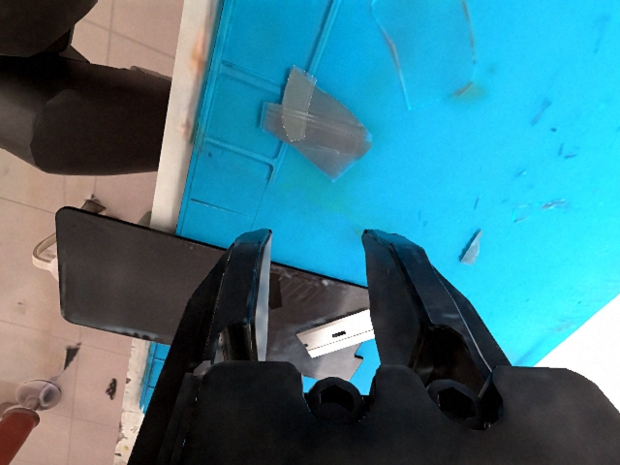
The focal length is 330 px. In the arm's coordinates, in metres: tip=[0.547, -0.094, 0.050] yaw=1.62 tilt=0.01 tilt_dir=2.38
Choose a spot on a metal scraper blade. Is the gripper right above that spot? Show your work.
Metal scraper blade: at (320, 338)
Spot straight below the gripper: (312, 198)
Offset right in the image ≈ 0.008 m
Offset up in the image ≈ -0.075 m
Image right, in the arm's axes = (cos(yaw), sin(yaw)) = (cos(1.62), sin(1.62)) = (-0.049, 0.999)
Image up, in the arm's axes = (-sin(yaw), cos(yaw)) = (-0.999, -0.049)
Move = offset right * image right + offset up * image up = 0.008 * (-0.049, 0.999) + (-0.075) * (-0.999, -0.049) = (0.075, 0.012) m
Target = tip + move = (0.547, -0.094) + (0.075, 0.012) = (0.622, -0.082) m
Length of the move = sqrt(0.075^2 + 0.012^2) = 0.076 m
Lined up (within 0.02 m)? 0.076 >= 0.02, so no
